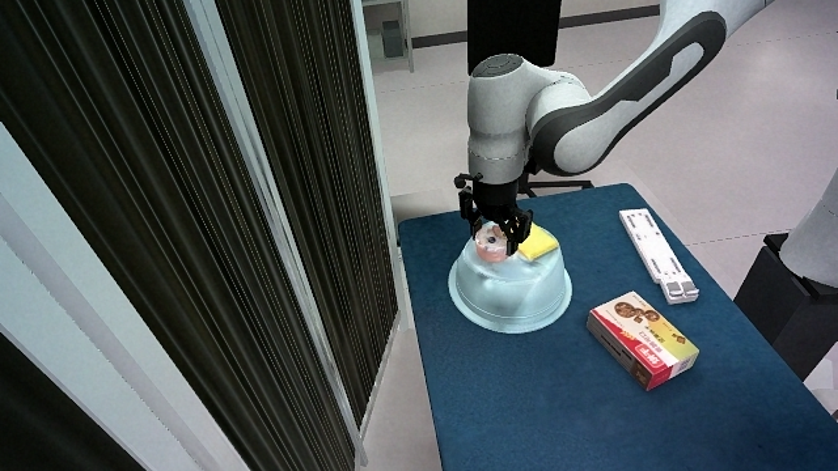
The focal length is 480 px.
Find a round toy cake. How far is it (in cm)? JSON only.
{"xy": [486, 242], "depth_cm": 86.2}
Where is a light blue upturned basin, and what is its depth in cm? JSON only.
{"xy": [483, 287], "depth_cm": 88.7}
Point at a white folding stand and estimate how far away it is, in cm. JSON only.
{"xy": [659, 247], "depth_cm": 100.8}
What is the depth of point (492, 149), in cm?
70.9
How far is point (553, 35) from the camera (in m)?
2.06
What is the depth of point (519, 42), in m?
2.06
